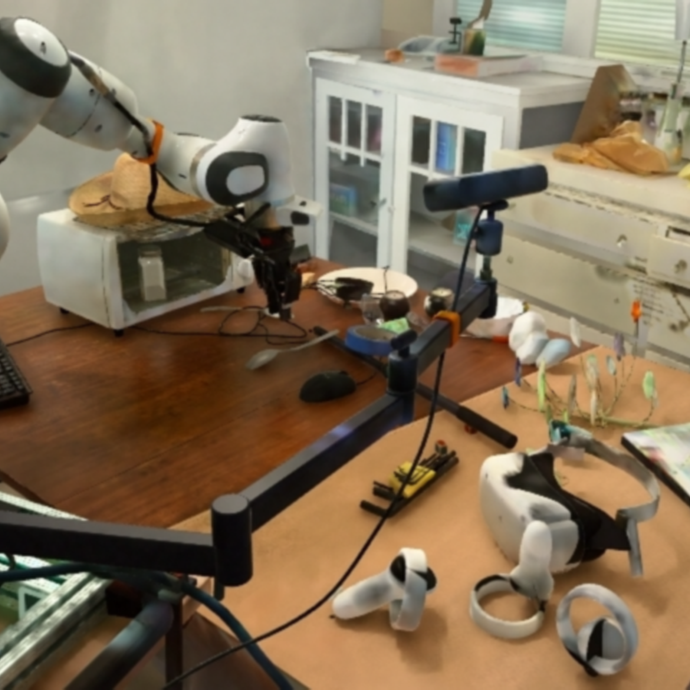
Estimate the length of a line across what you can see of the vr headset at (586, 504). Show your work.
Physical size ≈ 22.6 cm
Edges: (480, 500), (658, 507)
Apparent size = sqrt((658 - 480)^2 + (507 - 500)^2) = 178 px
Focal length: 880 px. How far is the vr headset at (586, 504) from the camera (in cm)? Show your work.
Distance = focal length * physical size / apparent size = 880 * 22.6 / 178 = 111.7 cm
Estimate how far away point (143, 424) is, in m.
1.395
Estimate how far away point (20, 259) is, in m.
3.176
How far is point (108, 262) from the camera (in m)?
1.611
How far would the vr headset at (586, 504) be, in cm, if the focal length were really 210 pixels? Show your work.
Distance = focal length * physical size / apparent size = 210 * 22.6 / 178 = 26.7 cm
